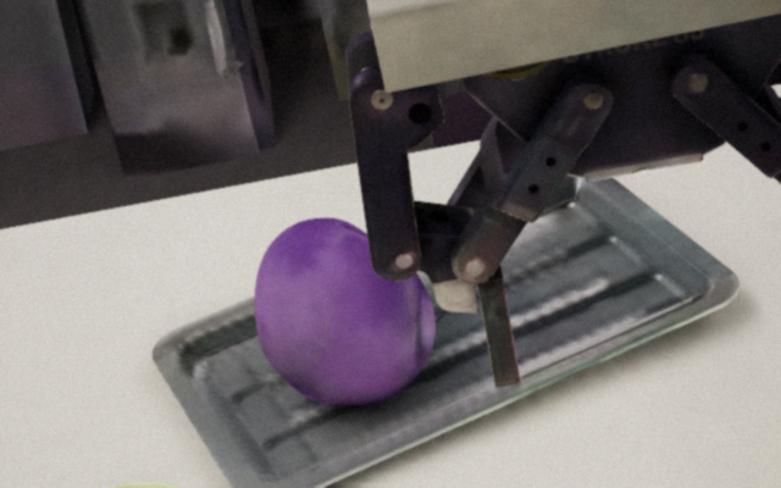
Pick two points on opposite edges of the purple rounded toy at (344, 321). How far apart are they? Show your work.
Physical size ≈ 7.9 cm
Endpoints: (262, 258), (416, 377)
Apparent size = sqrt((416 - 262)^2 + (377 - 258)^2) = 195 px
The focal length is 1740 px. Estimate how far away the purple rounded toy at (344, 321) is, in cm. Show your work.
Depth = focal length * physical size / apparent size = 1740 * 7.9 / 195 = 70.5 cm
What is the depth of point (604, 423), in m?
0.69
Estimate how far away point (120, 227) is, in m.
0.89
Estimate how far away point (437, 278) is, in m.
0.46
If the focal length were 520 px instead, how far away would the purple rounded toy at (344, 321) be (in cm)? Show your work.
Depth = focal length * physical size / apparent size = 520 * 7.9 / 195 = 21.1 cm
